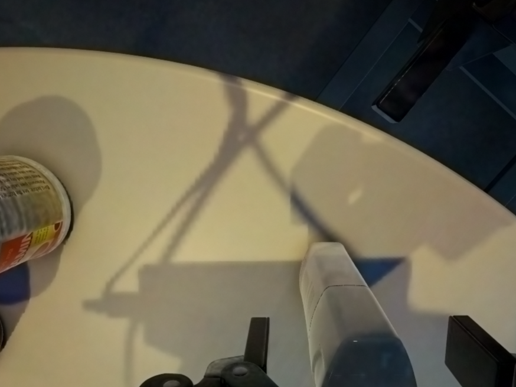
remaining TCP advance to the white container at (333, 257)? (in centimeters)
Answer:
3.2 cm
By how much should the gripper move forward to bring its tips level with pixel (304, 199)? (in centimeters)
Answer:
6.8 cm
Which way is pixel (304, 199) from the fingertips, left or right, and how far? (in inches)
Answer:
Left 0.7 in
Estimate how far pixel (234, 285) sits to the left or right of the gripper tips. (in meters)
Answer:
Left 0.057 m
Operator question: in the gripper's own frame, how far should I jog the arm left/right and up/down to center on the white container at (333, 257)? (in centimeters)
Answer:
Left 0.6 cm; up 2.2 cm
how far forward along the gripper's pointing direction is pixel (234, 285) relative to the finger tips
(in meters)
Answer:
0.068 m
